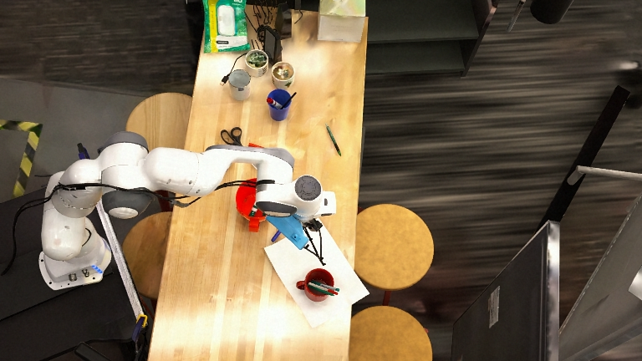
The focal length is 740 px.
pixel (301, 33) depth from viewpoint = 8.8ft.
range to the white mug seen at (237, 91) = 8.2ft.
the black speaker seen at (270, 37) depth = 8.2ft.
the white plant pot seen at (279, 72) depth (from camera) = 8.4ft.
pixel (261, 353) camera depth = 7.2ft.
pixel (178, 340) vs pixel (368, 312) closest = Pixel (178, 340).
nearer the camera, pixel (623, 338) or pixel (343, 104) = Pixel (623, 338).
